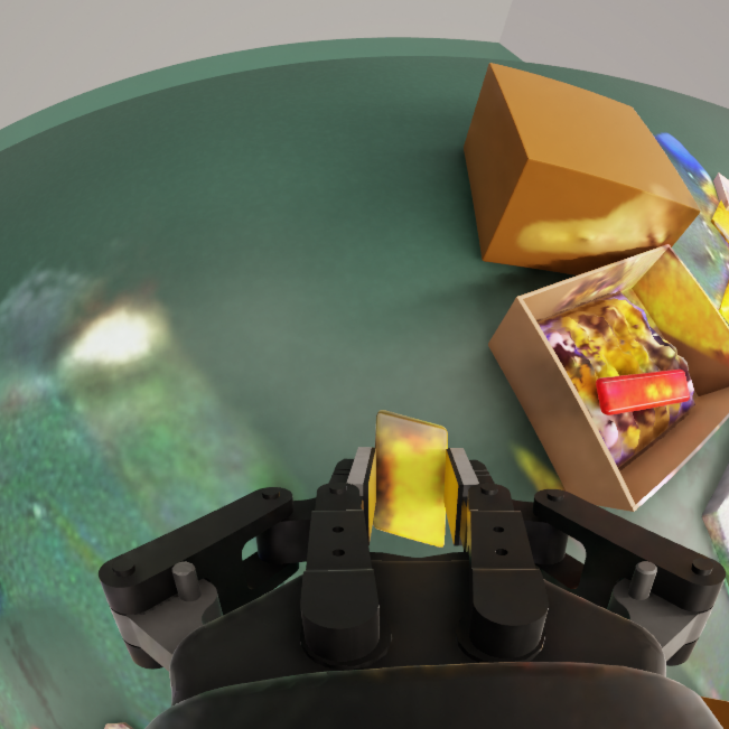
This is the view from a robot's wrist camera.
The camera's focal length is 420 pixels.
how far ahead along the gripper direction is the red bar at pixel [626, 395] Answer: 89 mm
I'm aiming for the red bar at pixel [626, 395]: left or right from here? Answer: right
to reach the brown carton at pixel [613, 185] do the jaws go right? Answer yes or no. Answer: yes
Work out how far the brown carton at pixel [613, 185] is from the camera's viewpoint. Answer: 263 mm
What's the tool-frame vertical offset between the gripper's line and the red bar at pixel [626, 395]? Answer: 9 mm up
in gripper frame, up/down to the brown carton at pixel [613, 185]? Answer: 156 mm up
